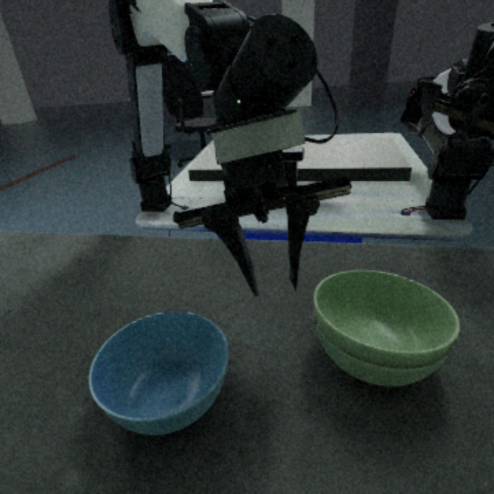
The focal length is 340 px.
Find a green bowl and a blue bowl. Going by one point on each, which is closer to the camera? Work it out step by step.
Green bowl: at (353, 368), depth ≈ 31.6 cm
Blue bowl: at (179, 386), depth ≈ 35.8 cm
Depths: 31.6 < 35.8
Closer to the camera: green bowl
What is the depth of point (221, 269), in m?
0.553
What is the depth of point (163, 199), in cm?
77.7
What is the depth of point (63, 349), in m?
0.425
